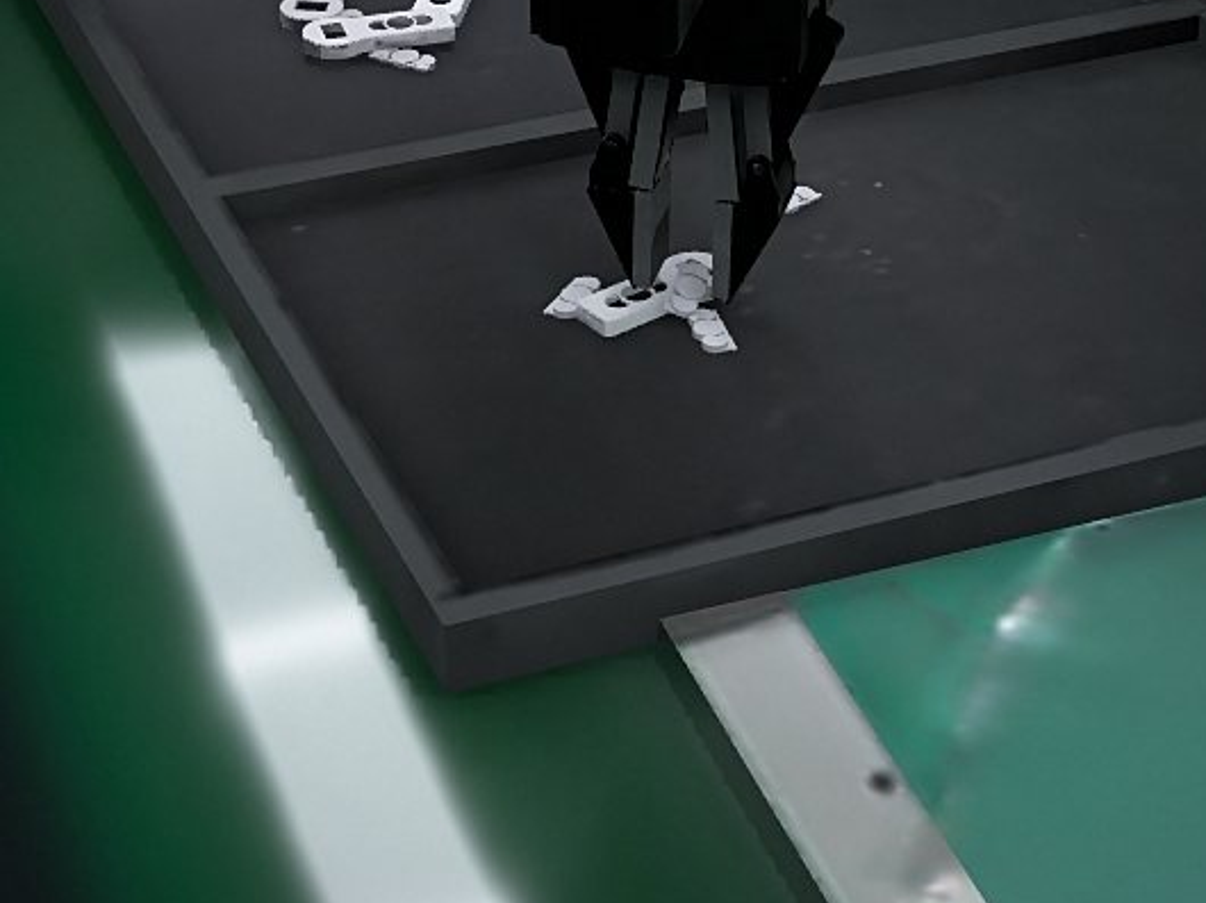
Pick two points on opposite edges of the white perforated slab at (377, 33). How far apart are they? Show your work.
Actual span ~ 5.9 cm
Opposite edges: (302, 41), (454, 26)
Span in pixels = sqrt((454 - 302)**2 + (41 - 26)**2) = 153 px
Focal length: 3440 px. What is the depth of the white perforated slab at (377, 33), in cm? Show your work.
Depth = focal length * actual span / span in pixels = 3440 * 5.9 / 153 = 132.7 cm
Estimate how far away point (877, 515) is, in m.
1.060
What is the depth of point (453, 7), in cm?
135.0
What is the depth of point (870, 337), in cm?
116.7
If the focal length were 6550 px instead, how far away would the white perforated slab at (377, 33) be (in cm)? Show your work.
Depth = focal length * actual span / span in pixels = 6550 * 5.9 / 153 = 252.6 cm
